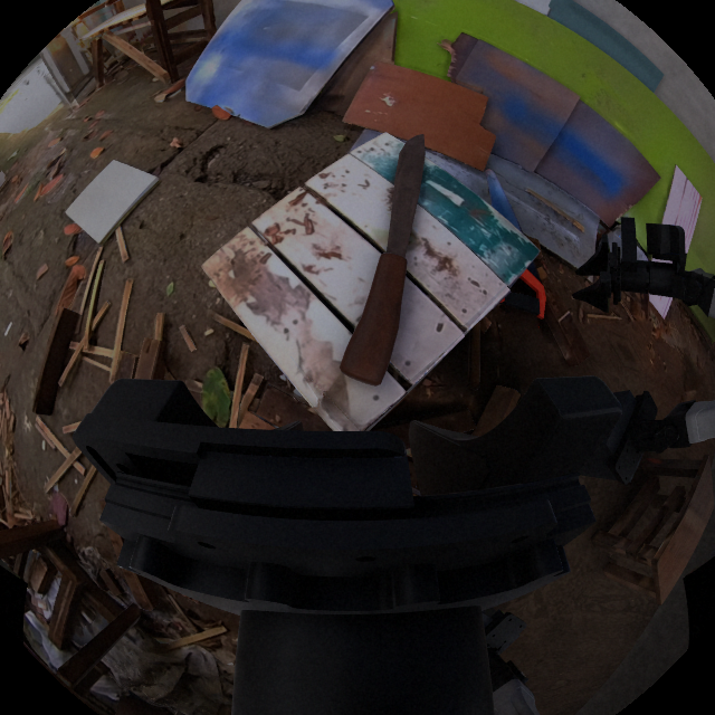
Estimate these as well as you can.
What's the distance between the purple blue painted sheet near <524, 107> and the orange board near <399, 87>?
Approximately 41.7 cm

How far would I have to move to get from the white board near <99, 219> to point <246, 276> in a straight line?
Approximately 82.7 cm

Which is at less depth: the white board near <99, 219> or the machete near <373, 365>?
The machete

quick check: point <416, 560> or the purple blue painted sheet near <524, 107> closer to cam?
Point <416, 560>

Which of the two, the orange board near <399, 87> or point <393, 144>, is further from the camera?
The orange board near <399, 87>

